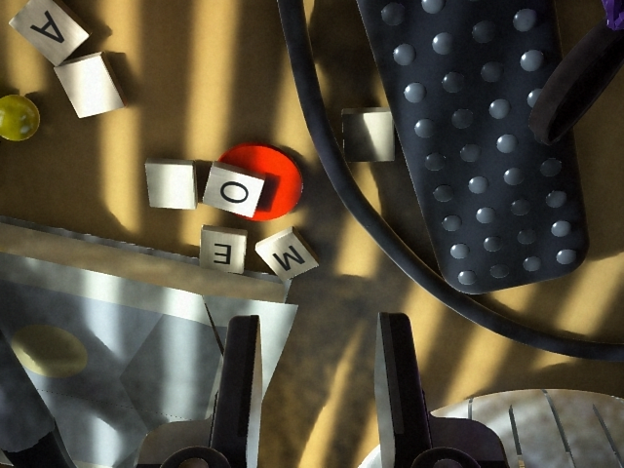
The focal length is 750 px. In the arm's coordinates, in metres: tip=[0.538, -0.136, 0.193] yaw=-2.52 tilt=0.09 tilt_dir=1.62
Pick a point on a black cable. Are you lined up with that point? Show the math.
Black cable: at (332, 162)
Where the gripper would land: (334, 86)
Gap right in the picture ≈ 0.000 m
Gap up in the picture ≈ -0.021 m
Picture right, in the arm's axes = (cos(yaw), sin(yaw)) = (cos(-2.52), sin(-2.52)) = (-0.813, -0.582)
Picture up, in the arm's axes = (-sin(yaw), cos(yaw)) = (0.582, -0.813)
Move = gap right · picture right + gap up · picture up = 0.000 · (-0.813, -0.582) + (-0.021) · (0.582, -0.813) = (-0.012, 0.017) m
Goal = tip + move = (0.538, -0.136) + (-0.012, 0.017) = (0.526, -0.119) m
Length of the move = √((-0.012)² + 0.017²) = 0.021 m
Lined up (within 0.02 m)? 0.021 ≥ 0.02, so no
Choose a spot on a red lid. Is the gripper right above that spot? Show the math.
Red lid: at (268, 160)
Where the gripper would land: (334, 86)
Gap right in the picture ≈ -0.023 m
Gap up in the picture ≈ -0.028 m
Picture right, in the arm's axes = (cos(yaw), sin(yaw)) = (cos(-2.52), sin(-2.52)) = (-0.813, -0.582)
Picture up, in the arm's axes = (-sin(yaw), cos(yaw)) = (0.582, -0.813)
Move = gap right · picture right + gap up · picture up = -0.023 · (-0.813, -0.582) + (-0.028) · (0.582, -0.813) = (0.002, 0.036) m
Goal = tip + move = (0.538, -0.136) + (0.002, 0.036) = (0.540, -0.100) m
Length of the move = √(0.002² + 0.036²) = 0.036 m
Lined up (within 0.02 m)? 0.036 ≥ 0.02, so no
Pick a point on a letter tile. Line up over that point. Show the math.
Letter tile: at (244, 189)
Where the gripper would land: (334, 86)
Gap right in the picture ≈ -0.032 m
Gap up in the picture ≈ -0.038 m
Picture right, in the arm's axes = (cos(yaw), sin(yaw)) = (cos(-2.52), sin(-2.52)) = (-0.813, -0.582)
Picture up, in the arm's axes = (-sin(yaw), cos(yaw)) = (0.582, -0.813)
Move = gap right · picture right + gap up · picture up = -0.032 · (-0.813, -0.582) + (-0.038) · (0.582, -0.813) = (0.004, 0.050) m
Goal = tip + move = (0.538, -0.136) + (0.004, 0.050) = (0.542, -0.086) m
Length of the move = √(0.004² + 0.050²) = 0.050 m
Lined up before the move (within 0.02 m)? 0.050 ≥ 0.02, so no
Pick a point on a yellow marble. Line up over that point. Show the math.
Yellow marble: at (16, 117)
Where the gripper would land: (334, 86)
Gap right in the picture ≈ -0.108 m
Gap up in the picture ≈ -0.006 m
Picture right, in the arm's axes = (cos(yaw), sin(yaw)) = (cos(-2.52), sin(-2.52)) = (-0.813, -0.582)
Picture up, in the arm's axes = (-sin(yaw), cos(yaw)) = (0.582, -0.813)
Move = gap right · picture right + gap up · picture up = -0.108 · (-0.813, -0.582) + (-0.006) · (0.582, -0.813) = (0.084, 0.068) m
Goal = tip + move = (0.538, -0.136) + (0.084, 0.068) = (0.622, -0.068) m
Length of the move = √(0.084² + 0.068²) = 0.108 m
Lined up before the move (within 0.02 m)? 0.108 ≥ 0.02, so no
